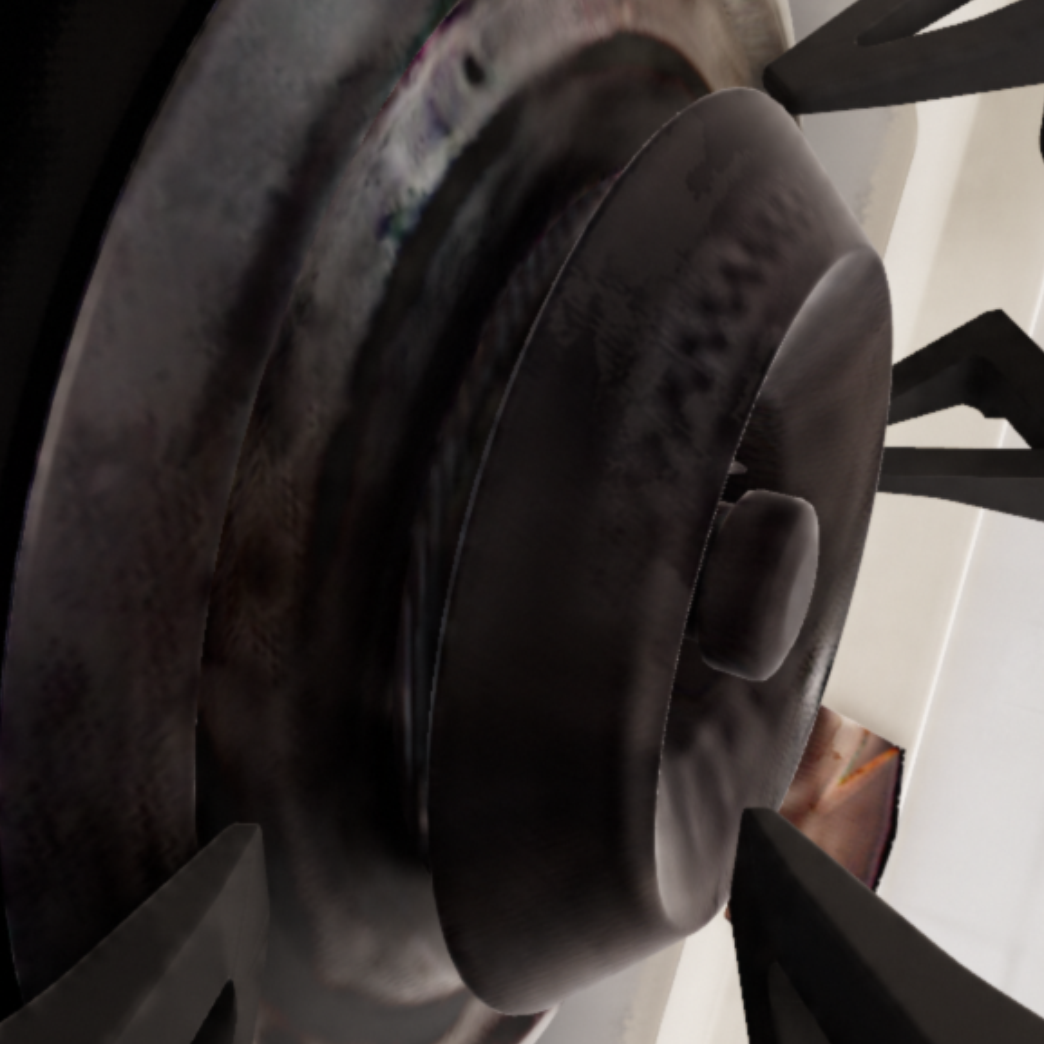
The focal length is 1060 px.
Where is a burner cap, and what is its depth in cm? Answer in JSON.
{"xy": [605, 782], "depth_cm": 11.7}
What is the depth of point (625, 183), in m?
0.116
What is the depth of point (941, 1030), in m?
0.067
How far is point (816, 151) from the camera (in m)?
0.244
